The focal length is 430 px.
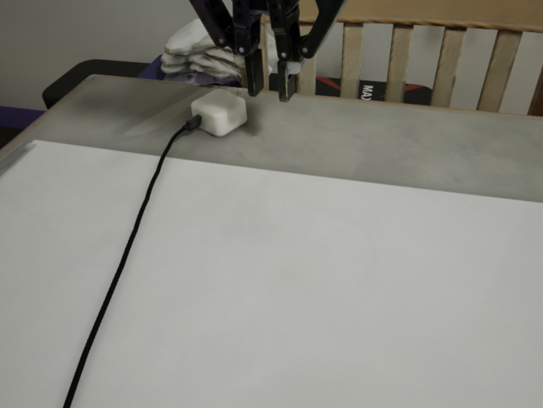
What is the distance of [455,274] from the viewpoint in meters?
0.307

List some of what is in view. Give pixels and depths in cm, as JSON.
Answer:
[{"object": "phone charger", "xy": [222, 104], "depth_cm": 44.9}, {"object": "black charging cable", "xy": [90, 341], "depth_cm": 27.6}]

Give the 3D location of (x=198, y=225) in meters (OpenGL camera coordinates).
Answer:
(-0.059, -0.017, -0.352)

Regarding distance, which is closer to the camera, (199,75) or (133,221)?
(133,221)

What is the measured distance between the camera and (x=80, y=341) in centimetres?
27.9

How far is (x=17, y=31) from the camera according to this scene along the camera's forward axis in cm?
158.9

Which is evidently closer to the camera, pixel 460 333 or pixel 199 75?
pixel 460 333

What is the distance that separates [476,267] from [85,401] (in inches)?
10.62

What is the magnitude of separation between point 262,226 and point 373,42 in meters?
1.110

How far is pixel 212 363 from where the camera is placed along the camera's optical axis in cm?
26.6

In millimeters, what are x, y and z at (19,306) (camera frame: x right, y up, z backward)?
(-173, -71, -300)

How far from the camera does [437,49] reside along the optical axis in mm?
1258

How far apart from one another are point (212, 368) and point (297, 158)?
0.737ft

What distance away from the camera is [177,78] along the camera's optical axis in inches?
44.55

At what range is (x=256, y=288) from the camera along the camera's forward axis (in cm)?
30.5

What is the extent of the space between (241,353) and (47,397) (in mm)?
114

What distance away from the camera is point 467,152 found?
0.420 m

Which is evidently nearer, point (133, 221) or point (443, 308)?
point (443, 308)
